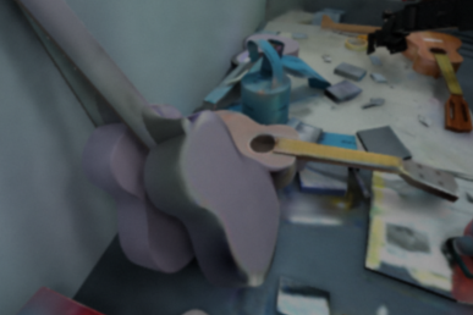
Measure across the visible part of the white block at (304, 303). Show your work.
Physical span ≈ 8.6 cm
Opposite edges: (277, 295), (329, 312)
Apparent span = √((329 - 277)² + (312 - 295)²) = 55 px
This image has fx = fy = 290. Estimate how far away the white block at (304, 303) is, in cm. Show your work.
Distance from the camera = focal length × physical span / apparent span = 290 × 8.6 / 55 = 45.3 cm
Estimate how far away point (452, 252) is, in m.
0.542
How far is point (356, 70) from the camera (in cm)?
105.4
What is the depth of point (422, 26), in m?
0.840
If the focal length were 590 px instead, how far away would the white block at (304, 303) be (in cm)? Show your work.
Distance from the camera = focal length × physical span / apparent span = 590 × 8.6 / 55 = 92.3 cm
